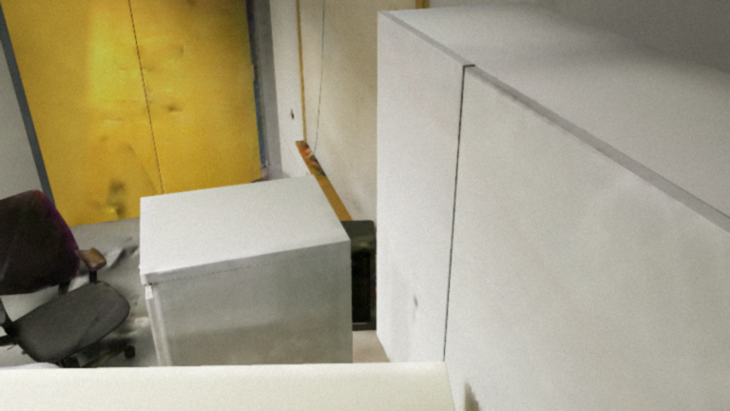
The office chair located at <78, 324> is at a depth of 296.0 centimeters.
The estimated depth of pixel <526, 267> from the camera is 75.5 centimeters.
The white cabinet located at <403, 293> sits 125.3 centimeters from the camera.
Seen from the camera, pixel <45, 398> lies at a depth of 91.0 centimeters.
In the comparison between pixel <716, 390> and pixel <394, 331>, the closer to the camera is pixel <716, 390>.
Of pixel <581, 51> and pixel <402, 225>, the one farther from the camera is pixel <402, 225>.
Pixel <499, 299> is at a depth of 83.7 centimeters.
